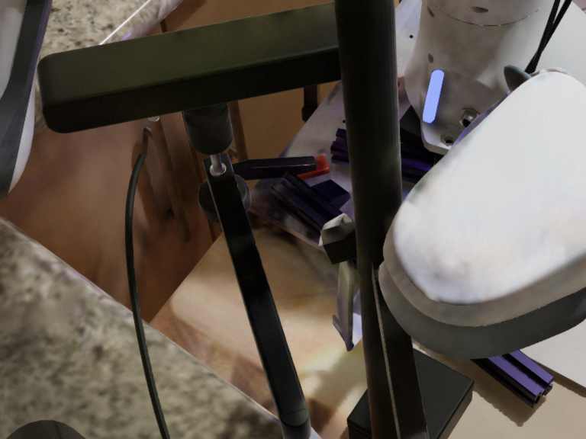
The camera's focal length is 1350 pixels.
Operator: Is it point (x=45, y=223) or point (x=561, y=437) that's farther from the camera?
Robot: point (x=45, y=223)
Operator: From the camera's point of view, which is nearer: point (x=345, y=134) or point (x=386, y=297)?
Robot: point (x=386, y=297)
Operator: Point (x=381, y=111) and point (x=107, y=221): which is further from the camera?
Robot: point (x=107, y=221)
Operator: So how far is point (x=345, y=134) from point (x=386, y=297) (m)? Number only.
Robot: 0.48
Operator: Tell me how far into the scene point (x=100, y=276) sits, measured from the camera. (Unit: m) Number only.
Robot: 1.46
